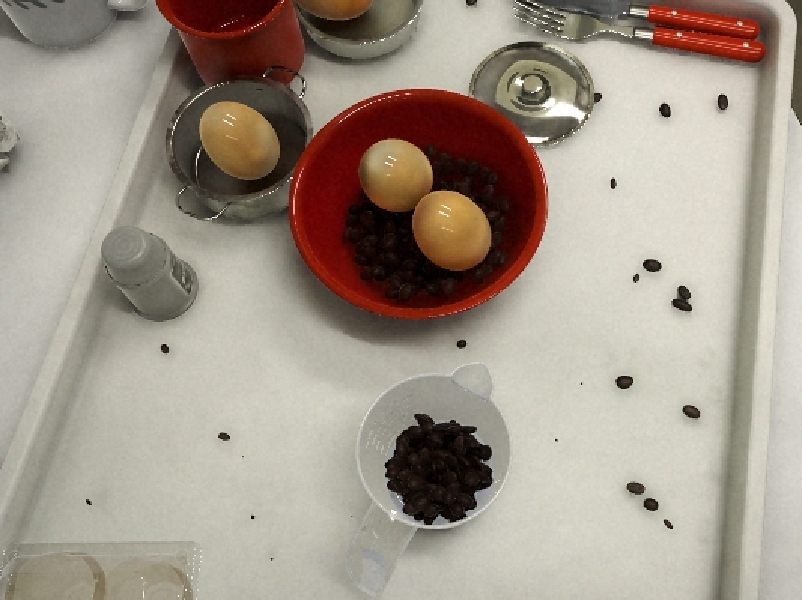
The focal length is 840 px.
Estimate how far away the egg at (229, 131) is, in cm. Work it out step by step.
Physical size ≈ 5.8 cm
Edges: (207, 109), (270, 172)
Apparent size = √((270 − 207)² + (172 − 109)²) = 89 px
Distance = focal length × physical size / apparent size = 840 × 5.8 / 89 = 54.7 cm
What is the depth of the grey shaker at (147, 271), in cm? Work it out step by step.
Physical size ≈ 3.9 cm
Edges: (125, 294), (170, 249)
Apparent size = √((170 − 125)² + (294 − 249)²) = 64 px
Distance = focal length × physical size / apparent size = 840 × 3.9 / 64 = 51.2 cm
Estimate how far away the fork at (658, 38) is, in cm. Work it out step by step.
Physical size ≈ 18.2 cm
Edges: (523, 14), (762, 58)
Apparent size = √((762 − 523)² + (58 − 14)²) = 243 px
Distance = focal length × physical size / apparent size = 840 × 18.2 / 243 = 62.9 cm
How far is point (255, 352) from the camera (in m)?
0.551
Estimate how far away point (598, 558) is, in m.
0.507
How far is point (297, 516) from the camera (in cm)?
51.3
